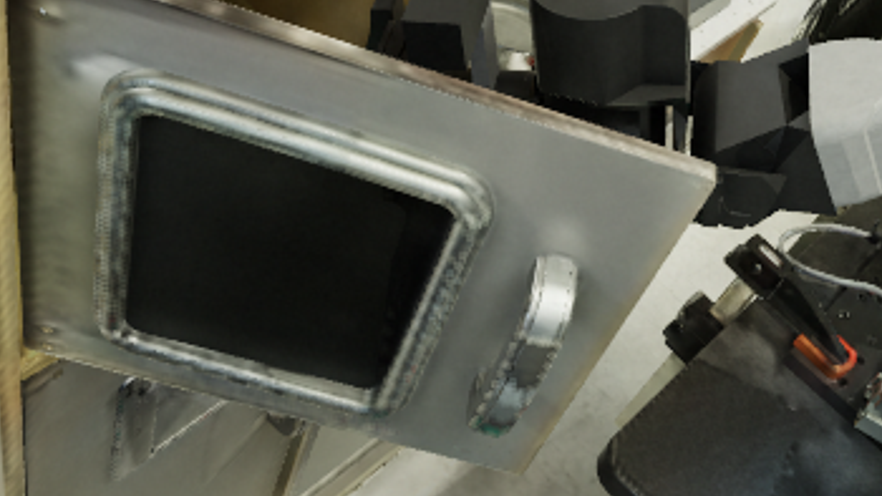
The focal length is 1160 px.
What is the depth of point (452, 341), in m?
0.510
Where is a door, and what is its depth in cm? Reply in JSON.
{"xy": [157, 174], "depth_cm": 44.3}
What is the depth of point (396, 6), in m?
0.572
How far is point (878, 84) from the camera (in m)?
0.513
